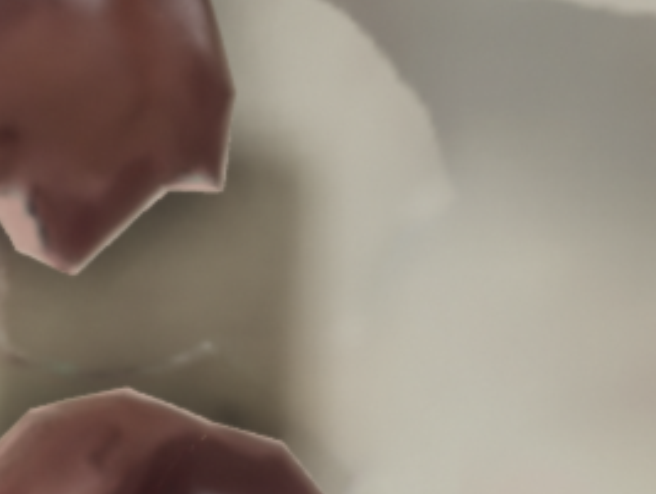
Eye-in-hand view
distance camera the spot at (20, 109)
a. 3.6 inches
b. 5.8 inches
b.
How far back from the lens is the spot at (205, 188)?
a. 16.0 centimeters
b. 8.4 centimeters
a.
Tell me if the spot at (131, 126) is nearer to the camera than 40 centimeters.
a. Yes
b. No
a.
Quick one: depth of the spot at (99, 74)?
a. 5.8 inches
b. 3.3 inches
a.
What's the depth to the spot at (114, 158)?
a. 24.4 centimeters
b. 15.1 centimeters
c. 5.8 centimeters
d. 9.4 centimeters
b.
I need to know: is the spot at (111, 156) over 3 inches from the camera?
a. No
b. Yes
b.
